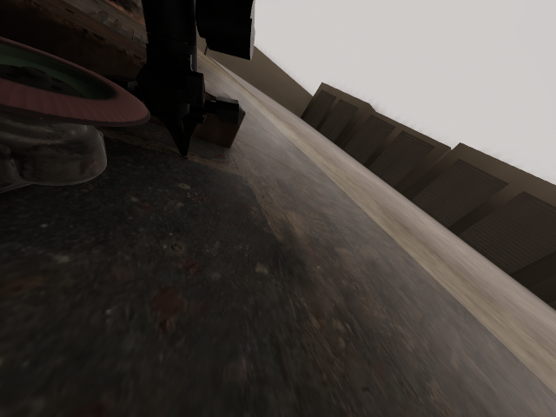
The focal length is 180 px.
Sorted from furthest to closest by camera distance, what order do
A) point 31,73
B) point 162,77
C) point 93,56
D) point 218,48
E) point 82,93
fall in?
point 93,56 > point 218,48 > point 162,77 > point 82,93 > point 31,73

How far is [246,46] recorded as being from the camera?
0.22m

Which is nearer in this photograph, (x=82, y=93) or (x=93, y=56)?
(x=82, y=93)

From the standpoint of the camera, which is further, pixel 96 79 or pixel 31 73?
pixel 96 79

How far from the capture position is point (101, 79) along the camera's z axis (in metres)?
0.13

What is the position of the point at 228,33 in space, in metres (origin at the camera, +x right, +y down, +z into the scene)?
(-0.058, -0.208, 0.213)

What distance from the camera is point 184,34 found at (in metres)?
0.22

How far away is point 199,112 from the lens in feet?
0.92

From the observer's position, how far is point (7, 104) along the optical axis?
0.238ft

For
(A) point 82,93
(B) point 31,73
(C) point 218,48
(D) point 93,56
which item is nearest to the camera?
(B) point 31,73

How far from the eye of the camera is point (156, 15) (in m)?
0.20

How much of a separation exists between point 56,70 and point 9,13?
0.780 feet

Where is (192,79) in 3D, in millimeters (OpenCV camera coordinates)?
(-99, -149, 206)

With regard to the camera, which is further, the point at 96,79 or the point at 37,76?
the point at 96,79

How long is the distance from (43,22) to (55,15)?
0.02 meters

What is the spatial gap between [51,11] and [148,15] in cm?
14.2

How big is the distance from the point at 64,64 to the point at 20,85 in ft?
0.22

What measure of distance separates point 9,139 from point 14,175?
0.02m

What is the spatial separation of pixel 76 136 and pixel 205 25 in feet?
0.64

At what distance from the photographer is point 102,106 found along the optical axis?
10.1 cm

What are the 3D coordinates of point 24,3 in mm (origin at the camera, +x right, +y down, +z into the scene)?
(-301, -244, 213)

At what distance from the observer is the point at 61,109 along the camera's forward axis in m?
0.08

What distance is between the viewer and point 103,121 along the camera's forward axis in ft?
0.32
